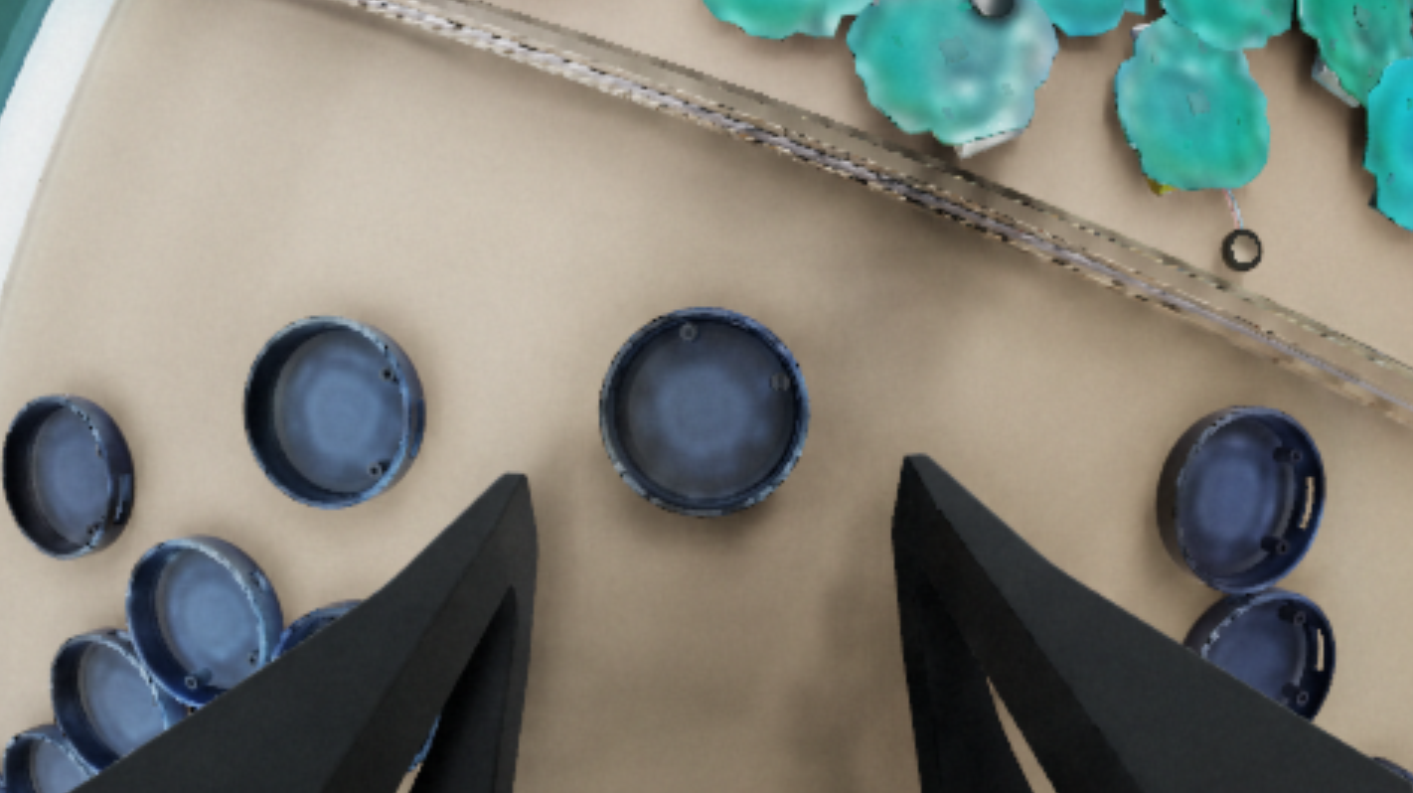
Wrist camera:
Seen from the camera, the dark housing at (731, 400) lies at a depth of 0.13 metres.
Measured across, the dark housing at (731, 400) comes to 0.03 metres.
